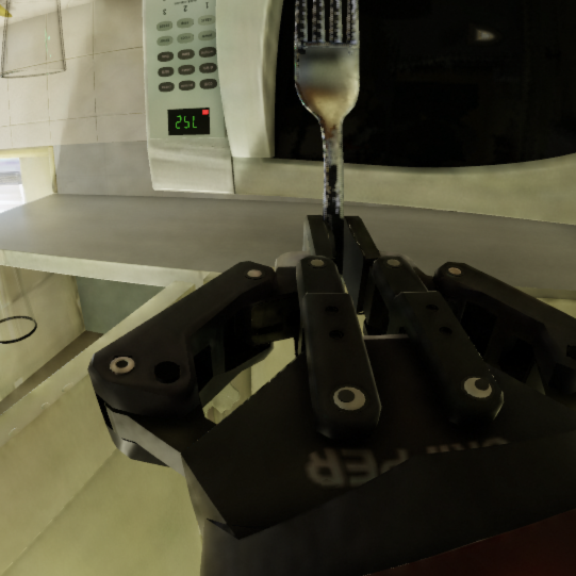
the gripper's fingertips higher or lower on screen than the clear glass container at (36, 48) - Lower
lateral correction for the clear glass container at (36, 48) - Left
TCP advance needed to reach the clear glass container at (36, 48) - 0.328 m
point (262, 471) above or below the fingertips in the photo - Below
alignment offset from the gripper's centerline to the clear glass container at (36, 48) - 0.289 m to the left and 0.090 m up
